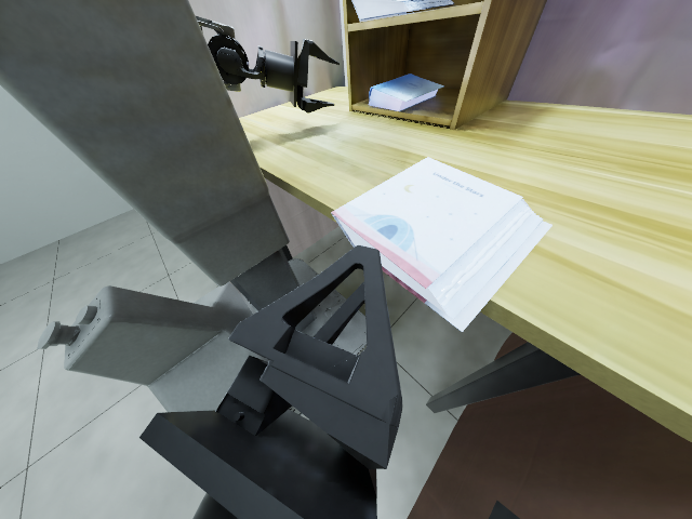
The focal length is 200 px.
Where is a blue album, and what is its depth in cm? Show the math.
Position in the image: (393, 91)
Opposite edges: (369, 104), (434, 82)
Size in the image = sqrt((434 - 369)^2 + (104 - 82)^2) = 69 px
Real size: about 18.1 cm
Depth = focal length * real size / size in the image = 200 * 18.1 / 69 = 52.5 cm
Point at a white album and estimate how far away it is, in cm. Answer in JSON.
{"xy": [477, 236], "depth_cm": 20.3}
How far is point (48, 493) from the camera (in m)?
0.670
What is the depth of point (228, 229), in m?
0.318
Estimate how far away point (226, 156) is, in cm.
25.8
